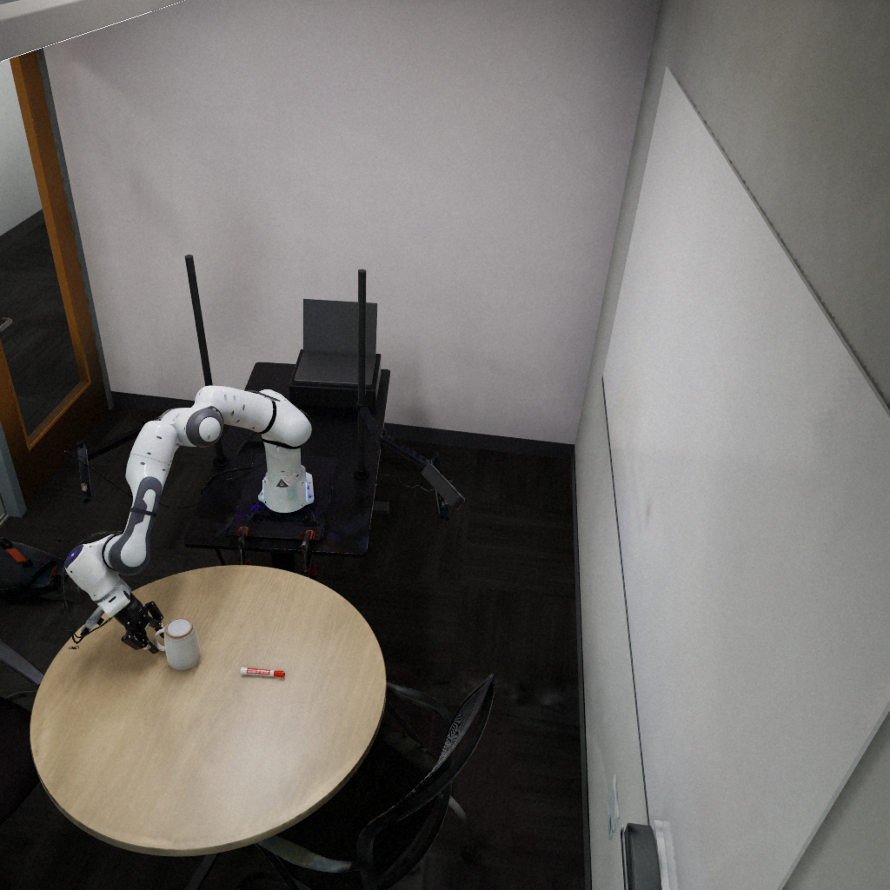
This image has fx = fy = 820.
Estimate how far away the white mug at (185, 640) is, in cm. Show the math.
True span ≈ 10.1 cm
Opposite edges: (166, 655), (196, 632)
Span in pixels = √((196 - 166)² + (655 - 632)²) = 38 px
Distance = focal length × true span / span in pixels = 820 × 10.1 / 38 = 217.9 cm
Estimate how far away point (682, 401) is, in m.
1.971
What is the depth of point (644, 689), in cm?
202.1
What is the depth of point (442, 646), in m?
3.313
